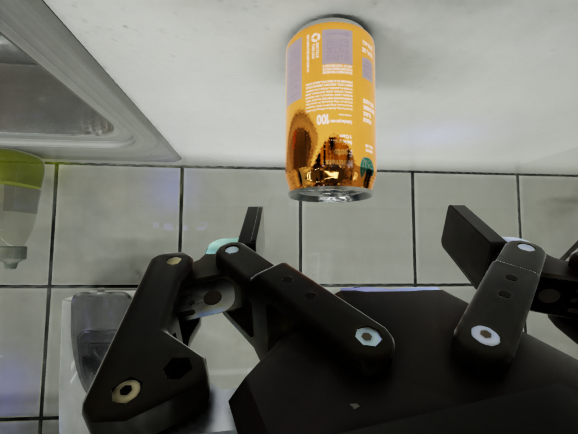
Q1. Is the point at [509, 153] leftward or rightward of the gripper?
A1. Right.

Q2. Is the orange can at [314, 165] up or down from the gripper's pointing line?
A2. Up.

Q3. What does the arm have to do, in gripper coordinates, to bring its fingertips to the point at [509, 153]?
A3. Right 290 millimetres, down 59 millimetres, forward 334 millimetres.

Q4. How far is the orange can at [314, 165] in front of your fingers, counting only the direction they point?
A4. About 29 millimetres.

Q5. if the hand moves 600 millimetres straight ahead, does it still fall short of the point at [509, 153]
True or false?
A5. False.

